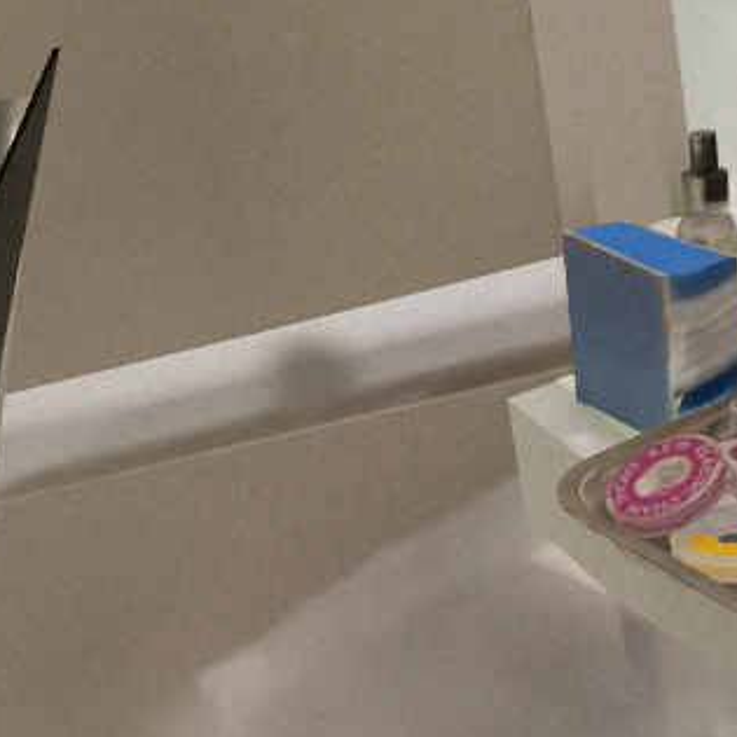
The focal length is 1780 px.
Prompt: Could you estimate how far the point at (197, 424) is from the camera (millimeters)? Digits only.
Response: 1105

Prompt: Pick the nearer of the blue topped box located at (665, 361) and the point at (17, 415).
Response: blue topped box located at (665, 361)

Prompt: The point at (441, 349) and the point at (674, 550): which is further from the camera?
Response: point at (441, 349)

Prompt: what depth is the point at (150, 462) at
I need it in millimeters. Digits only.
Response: 1118

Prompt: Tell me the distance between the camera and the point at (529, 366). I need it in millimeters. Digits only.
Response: 1122

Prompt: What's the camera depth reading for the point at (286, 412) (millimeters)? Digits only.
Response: 1109

